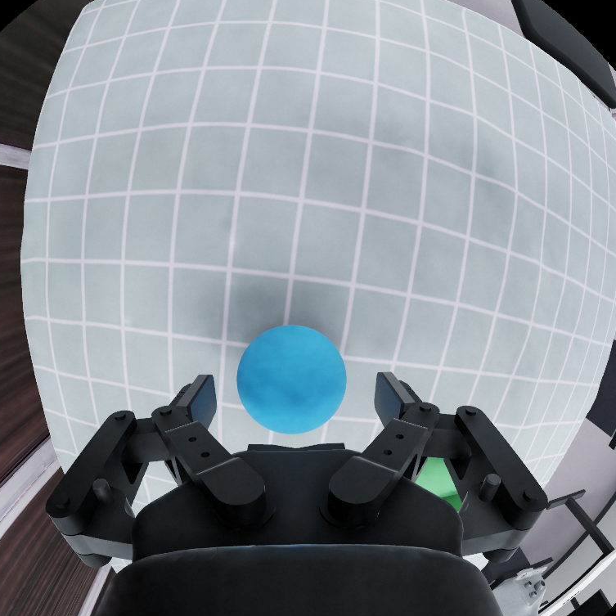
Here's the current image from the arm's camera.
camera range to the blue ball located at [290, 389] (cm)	12.6
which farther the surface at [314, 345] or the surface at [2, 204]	surface at [2, 204]
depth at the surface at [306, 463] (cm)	7.4
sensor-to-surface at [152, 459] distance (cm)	9.1
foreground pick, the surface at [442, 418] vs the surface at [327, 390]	surface at [442, 418]
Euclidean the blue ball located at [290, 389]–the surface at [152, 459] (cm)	6.7
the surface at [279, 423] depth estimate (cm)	13.1
